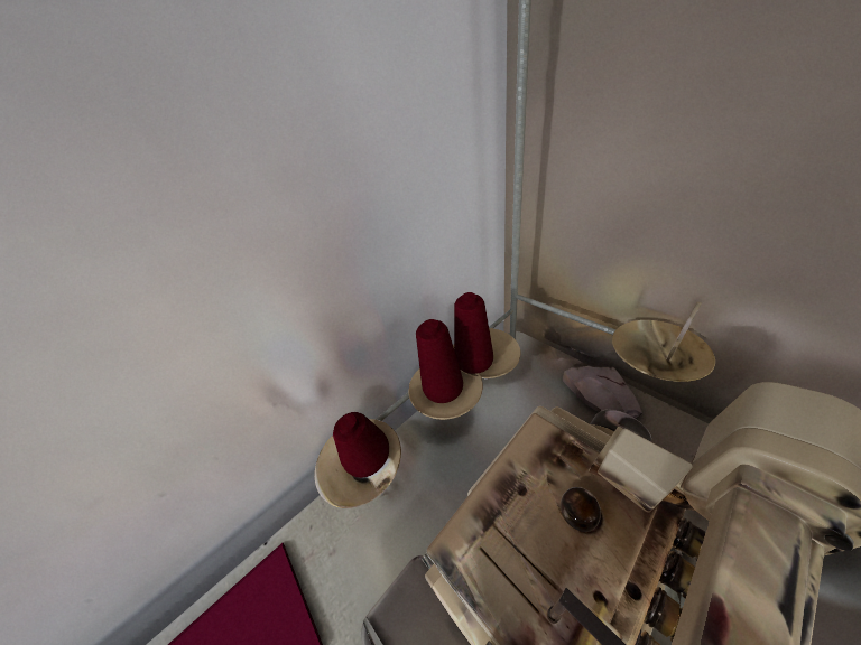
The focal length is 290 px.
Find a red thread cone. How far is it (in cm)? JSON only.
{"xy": [367, 445], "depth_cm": 32.0}
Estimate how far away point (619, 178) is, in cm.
38.3
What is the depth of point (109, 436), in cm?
27.9
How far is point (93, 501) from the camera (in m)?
0.29
